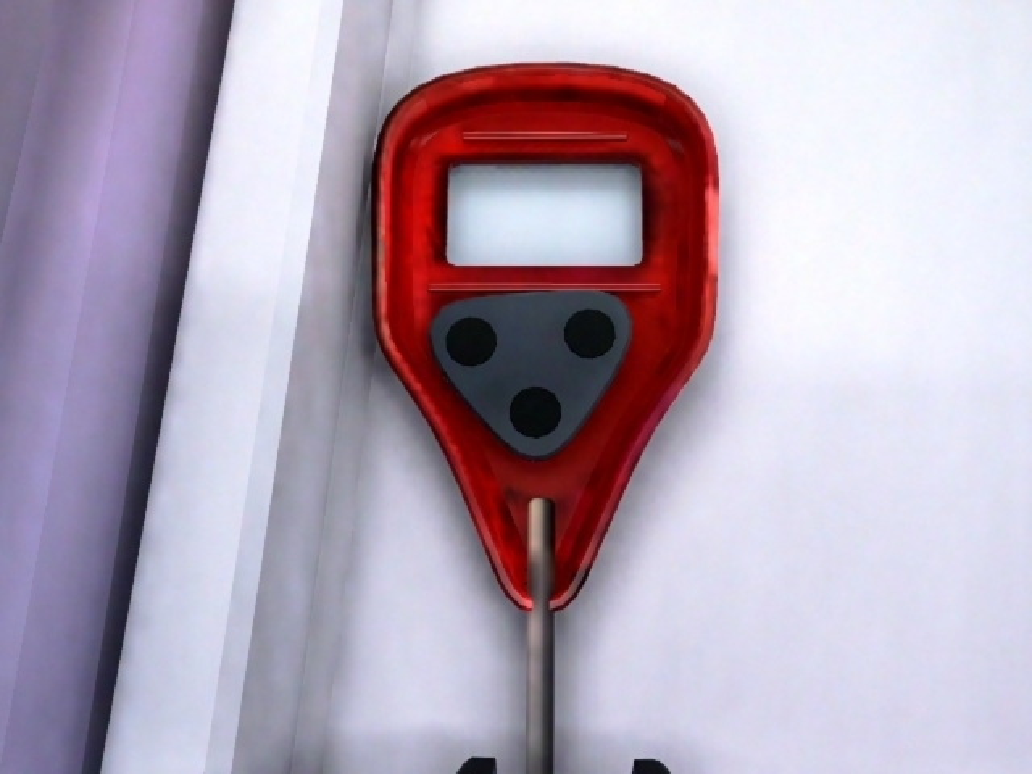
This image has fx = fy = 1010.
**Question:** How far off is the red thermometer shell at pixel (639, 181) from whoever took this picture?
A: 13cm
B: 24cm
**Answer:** A: 13cm

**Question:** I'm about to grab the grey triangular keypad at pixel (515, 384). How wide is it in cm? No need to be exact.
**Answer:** 2cm

